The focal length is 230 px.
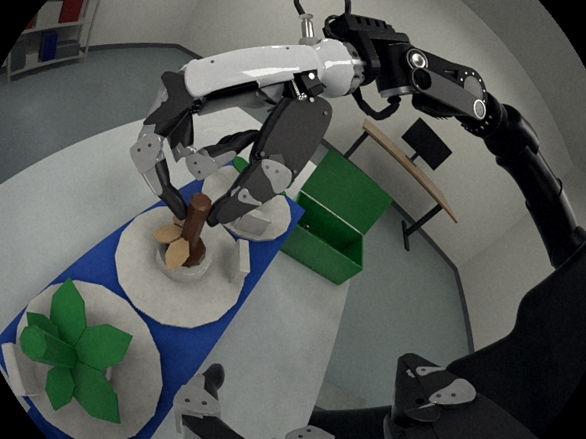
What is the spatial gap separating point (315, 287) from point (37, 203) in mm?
493

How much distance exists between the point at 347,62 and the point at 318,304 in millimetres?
356

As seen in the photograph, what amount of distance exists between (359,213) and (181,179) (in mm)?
347

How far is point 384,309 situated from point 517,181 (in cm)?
163.8

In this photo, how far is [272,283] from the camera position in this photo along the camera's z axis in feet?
1.156

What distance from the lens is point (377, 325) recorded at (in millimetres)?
1480

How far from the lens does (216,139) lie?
1.675ft

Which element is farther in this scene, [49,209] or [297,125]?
[49,209]

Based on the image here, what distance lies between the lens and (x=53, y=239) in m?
0.179

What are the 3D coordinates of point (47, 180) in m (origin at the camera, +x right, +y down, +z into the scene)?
(-0.389, -0.062, 0.204)

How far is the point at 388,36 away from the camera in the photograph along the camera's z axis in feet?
0.508

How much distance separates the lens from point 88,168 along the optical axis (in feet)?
0.875

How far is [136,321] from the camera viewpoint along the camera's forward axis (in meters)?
0.110

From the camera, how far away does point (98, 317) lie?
0.310ft

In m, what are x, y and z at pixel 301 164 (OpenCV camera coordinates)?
(0.005, -0.035, 0.139)

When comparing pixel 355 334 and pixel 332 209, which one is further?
pixel 355 334

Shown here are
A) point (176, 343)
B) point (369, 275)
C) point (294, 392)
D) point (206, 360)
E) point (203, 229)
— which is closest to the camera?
point (176, 343)
